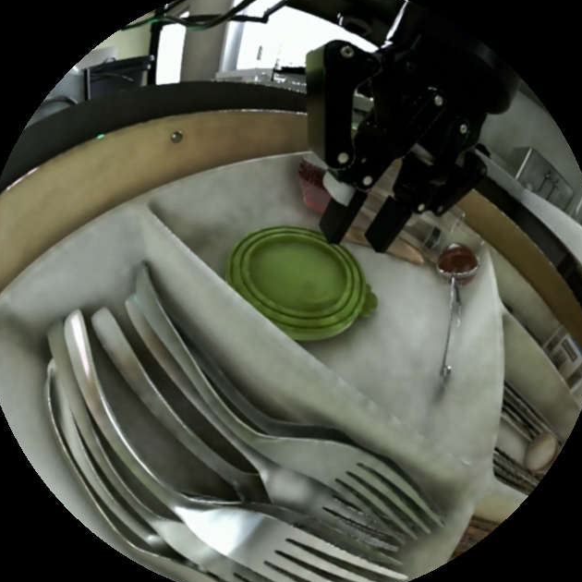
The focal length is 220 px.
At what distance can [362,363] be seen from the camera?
0.369 ft

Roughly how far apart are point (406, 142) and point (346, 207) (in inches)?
1.85

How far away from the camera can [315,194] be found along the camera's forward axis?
7.28 inches

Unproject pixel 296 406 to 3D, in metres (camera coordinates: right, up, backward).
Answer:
(0.002, -0.045, -0.076)

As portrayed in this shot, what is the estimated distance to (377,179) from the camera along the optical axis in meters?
0.090

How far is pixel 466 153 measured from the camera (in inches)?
3.39

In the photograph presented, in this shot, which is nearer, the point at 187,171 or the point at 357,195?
the point at 357,195

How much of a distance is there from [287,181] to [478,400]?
0.755ft

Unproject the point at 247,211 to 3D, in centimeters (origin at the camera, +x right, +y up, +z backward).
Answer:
(-3.8, 6.9, -17.5)

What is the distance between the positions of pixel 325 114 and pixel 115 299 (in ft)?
0.493

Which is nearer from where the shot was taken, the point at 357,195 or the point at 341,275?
the point at 357,195

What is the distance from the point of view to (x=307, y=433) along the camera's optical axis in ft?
0.217

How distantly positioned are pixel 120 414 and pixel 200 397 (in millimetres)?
50

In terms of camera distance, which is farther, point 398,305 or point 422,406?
point 398,305

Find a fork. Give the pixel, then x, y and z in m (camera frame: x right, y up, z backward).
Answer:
[223, 521], at (-0.021, -0.070, -0.036)

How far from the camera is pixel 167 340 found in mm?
81

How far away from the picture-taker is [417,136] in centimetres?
6.8

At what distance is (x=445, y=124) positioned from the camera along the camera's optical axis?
0.066 metres
